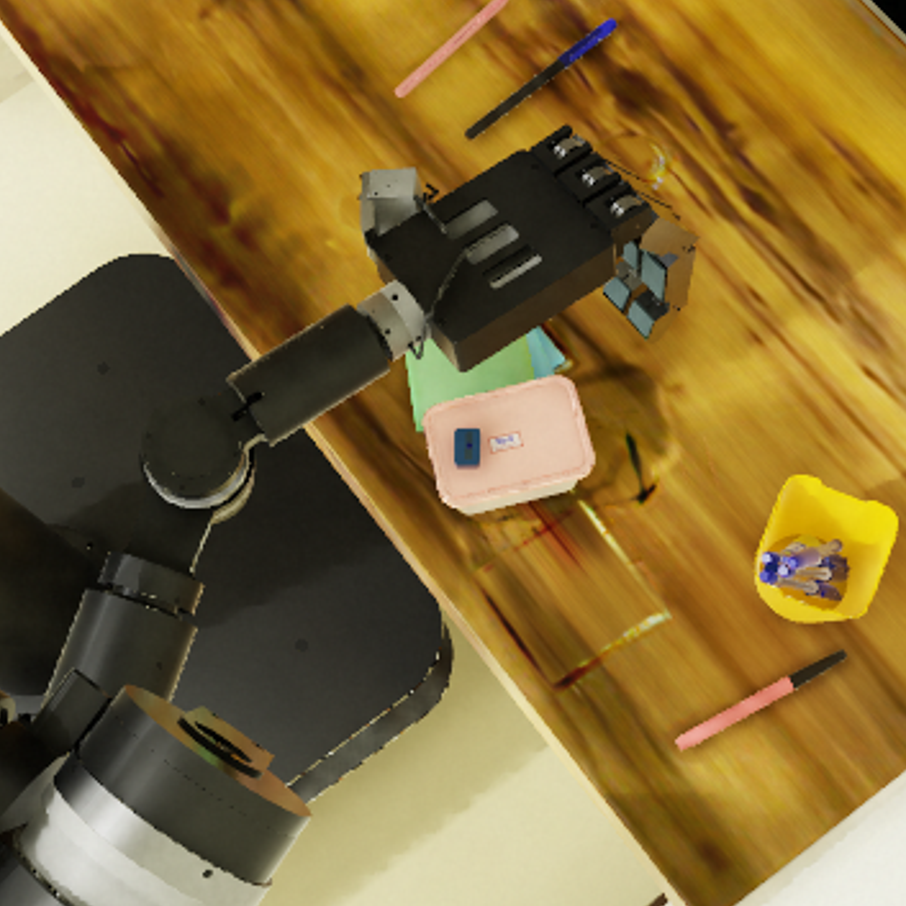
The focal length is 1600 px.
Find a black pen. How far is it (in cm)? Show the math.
Position in the image: (527, 91)
Opposite edges: (464, 137), (615, 21)
Span in pixels = √((615 − 464)² + (137 − 21)²) = 190 px
Actual span ≈ 15.4 cm
Depth = focal length × actual span ÷ span in pixels = 1600 × 15.4 ÷ 190 = 129.7 cm
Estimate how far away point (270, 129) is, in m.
1.282
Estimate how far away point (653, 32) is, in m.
1.276
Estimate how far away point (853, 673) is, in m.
1.114
